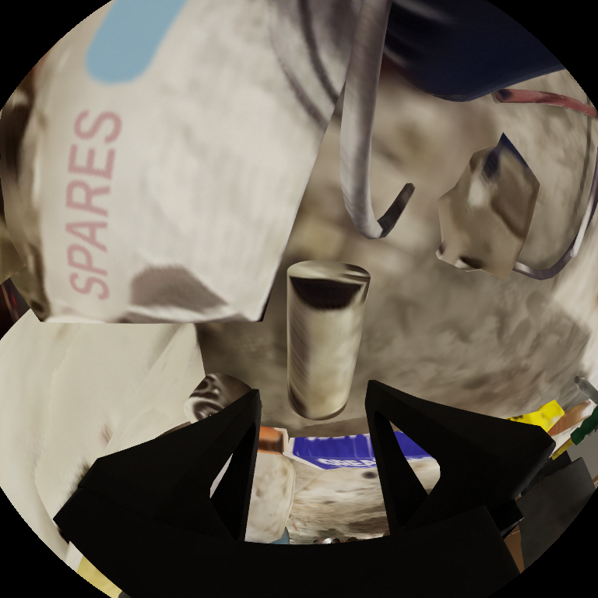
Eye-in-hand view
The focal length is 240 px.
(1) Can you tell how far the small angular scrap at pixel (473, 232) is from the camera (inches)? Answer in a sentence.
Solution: The small angular scrap at pixel (473, 232) has a depth from the camera of 2.8 in.
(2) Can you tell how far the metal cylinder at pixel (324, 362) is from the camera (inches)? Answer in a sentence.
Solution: The metal cylinder at pixel (324, 362) has a depth from the camera of 3.6 in.
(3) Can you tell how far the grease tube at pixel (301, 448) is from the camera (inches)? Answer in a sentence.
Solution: The grease tube at pixel (301, 448) has a depth from the camera of 5.8 in.
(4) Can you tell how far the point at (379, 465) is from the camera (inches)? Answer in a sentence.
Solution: The point at (379, 465) has a depth from the camera of 2.9 in.
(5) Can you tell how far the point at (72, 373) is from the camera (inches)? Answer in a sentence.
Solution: The point at (72, 373) has a depth from the camera of 2.8 in.
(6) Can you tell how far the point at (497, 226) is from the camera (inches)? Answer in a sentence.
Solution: The point at (497, 226) has a depth from the camera of 2.6 in.
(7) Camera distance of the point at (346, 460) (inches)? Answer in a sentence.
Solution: Looking through the camera, the point at (346, 460) is about 5.3 in away.
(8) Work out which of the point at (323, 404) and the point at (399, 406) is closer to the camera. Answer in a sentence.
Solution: Between the point at (323, 404) and the point at (399, 406), the lens is nearest to the point at (399, 406).
